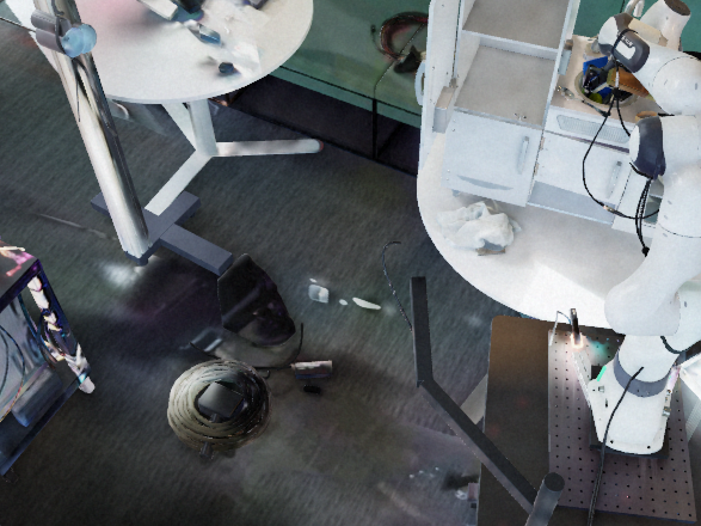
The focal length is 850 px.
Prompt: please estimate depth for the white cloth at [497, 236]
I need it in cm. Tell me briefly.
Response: 238 cm or so.

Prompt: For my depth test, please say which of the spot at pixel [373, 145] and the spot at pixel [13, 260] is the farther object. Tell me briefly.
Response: The spot at pixel [373, 145], by depth.

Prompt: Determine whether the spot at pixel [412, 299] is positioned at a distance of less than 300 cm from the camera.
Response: yes

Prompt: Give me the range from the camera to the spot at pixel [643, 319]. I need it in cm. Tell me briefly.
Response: Looks like 165 cm.

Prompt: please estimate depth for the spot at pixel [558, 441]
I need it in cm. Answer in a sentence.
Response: It's about 192 cm away.

